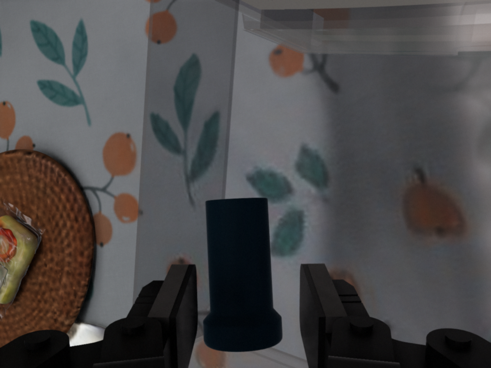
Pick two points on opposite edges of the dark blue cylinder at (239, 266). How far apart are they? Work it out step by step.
Actual size: about 4.8 cm
Edges: (236, 198), (243, 351)
Size in the image = sqrt((243 - 236)^2 + (351 - 198)^2) = 153 px
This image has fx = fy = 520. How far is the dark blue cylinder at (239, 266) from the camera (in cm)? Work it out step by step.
Distance from the camera = focal length * actual size / size in the image = 520 * 4.8 / 153 = 16.3 cm
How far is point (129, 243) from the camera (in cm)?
32.5
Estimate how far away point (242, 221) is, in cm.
16.8
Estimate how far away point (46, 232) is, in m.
0.35
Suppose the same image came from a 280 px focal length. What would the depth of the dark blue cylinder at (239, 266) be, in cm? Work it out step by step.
Distance from the camera = focal length * actual size / size in the image = 280 * 4.8 / 153 = 8.8 cm
